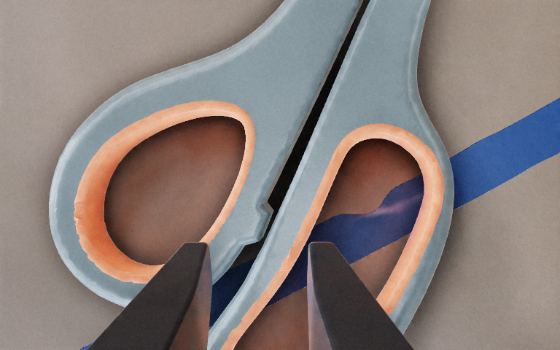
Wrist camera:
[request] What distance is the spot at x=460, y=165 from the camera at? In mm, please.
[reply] Somewhere near 111 millimetres.
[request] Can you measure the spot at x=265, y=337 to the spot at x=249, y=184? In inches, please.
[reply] Roughly 1.4 inches in a straight line.
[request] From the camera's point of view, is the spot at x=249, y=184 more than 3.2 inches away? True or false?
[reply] true
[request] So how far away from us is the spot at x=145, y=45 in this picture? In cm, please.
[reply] About 11.8 centimetres from the camera.
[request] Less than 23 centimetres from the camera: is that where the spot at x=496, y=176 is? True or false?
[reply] true
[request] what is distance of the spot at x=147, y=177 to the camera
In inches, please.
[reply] The camera is 4.7 inches from the spot at x=147, y=177.
